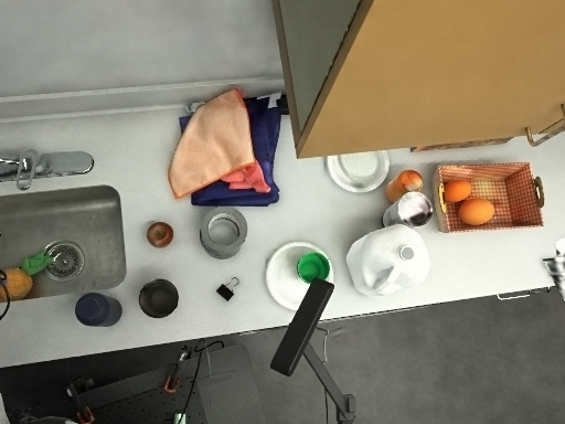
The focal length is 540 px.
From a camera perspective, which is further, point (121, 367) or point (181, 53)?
point (121, 367)

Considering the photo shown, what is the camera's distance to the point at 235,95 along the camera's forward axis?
1.410 metres

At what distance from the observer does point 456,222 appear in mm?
1492

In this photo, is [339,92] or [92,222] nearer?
[339,92]

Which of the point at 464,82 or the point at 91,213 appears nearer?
the point at 464,82

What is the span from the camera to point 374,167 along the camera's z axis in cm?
149.9

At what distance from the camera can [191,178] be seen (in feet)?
4.582

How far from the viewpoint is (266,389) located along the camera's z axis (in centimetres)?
218.3

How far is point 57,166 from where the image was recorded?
1.378 metres

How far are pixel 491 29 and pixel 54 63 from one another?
0.955 metres

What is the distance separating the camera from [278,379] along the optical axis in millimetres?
2197

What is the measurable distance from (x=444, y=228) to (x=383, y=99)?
0.766 metres

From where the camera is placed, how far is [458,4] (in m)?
0.527

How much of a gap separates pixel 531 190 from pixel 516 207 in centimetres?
6.6

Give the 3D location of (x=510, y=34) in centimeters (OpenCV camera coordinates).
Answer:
(25.3, -19.6, 60.4)

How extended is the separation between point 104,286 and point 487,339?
1.644m

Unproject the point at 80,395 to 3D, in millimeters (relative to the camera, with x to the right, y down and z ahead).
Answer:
(-490, 444, 1318)
